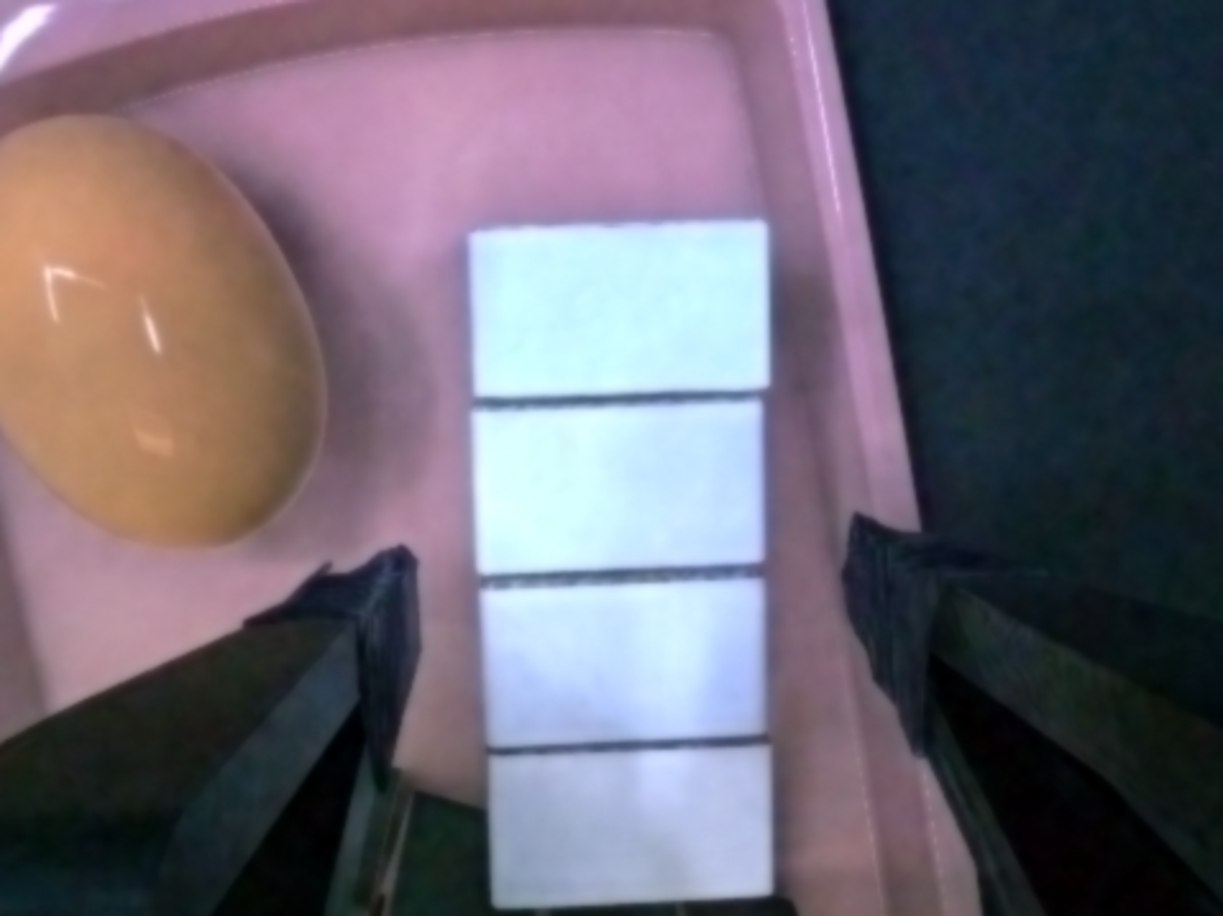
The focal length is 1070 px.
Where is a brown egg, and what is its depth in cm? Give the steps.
Position in the image: (200, 392)
Endpoints: (3, 135), (264, 526)
Apparent size = √((264 − 3)² + (526 − 135)²) = 470 px
True size ≈ 5.8 cm
Distance from the camera = focal length × true size / apparent size = 1070 × 5.8 / 470 = 13.2 cm
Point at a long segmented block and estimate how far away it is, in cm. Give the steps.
Position in the image: (594, 845)
Endpoints: (488, 828), (772, 815)
Apparent size = √((772 − 488)² + (828 − 815)²) = 284 px
True size ≈ 3.6 cm
Distance from the camera = focal length × true size / apparent size = 1070 × 3.6 / 284 = 13.6 cm
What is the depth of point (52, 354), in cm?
12.3
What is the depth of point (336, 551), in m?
0.17
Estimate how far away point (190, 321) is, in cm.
12.6
